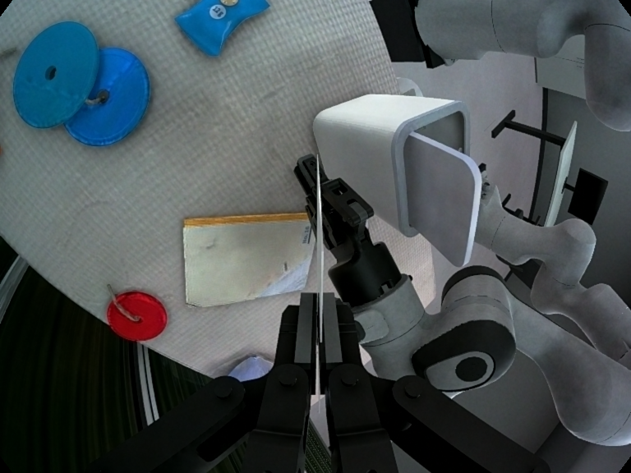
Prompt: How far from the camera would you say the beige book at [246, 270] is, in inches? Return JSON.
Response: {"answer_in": 15.6}

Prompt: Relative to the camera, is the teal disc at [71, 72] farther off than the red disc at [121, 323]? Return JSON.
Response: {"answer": false}

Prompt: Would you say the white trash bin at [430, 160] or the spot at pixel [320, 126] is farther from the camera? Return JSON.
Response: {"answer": "spot at pixel [320, 126]"}

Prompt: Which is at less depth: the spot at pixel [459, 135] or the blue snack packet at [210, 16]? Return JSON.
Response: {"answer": "blue snack packet at [210, 16]"}

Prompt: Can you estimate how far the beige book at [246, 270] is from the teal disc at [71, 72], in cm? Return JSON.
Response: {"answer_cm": 35.8}

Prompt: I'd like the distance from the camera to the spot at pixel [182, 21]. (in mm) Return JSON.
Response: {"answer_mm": 191}

